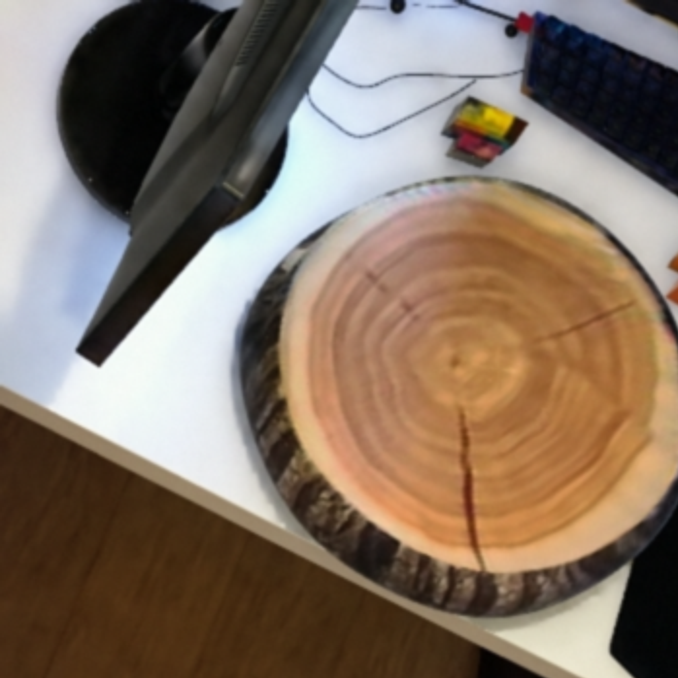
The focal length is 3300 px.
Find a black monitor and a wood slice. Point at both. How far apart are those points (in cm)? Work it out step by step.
Black monitor: at (187, 113), depth: about 239.2 cm
Wood slice: at (461, 405), depth: about 261.3 cm
Gap across the image: about 29.0 cm
Depth gap = 261.3 - 239.2 = 22.1 cm
Distance = sqrt(gap across the image^2 + depth gap^2) = sqrt(29.0^2 + 22.1^2) = 36.5 cm
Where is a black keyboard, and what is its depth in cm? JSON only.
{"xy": [659, 117], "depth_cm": 284.9}
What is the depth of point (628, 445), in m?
2.666
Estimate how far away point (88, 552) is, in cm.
331.6
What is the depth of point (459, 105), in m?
2.775
